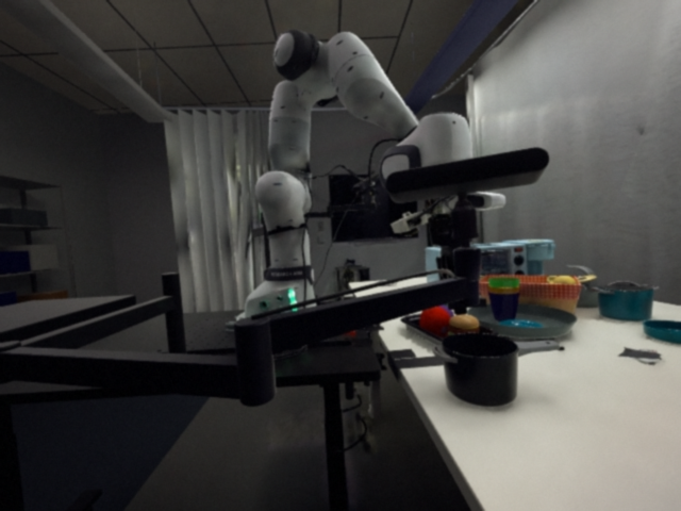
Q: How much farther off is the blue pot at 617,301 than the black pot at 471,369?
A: Approximately 35.2cm
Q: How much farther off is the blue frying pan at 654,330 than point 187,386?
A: Approximately 45.1cm
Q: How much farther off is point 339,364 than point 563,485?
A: Approximately 29.4cm
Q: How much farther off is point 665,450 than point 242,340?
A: Approximately 15.5cm
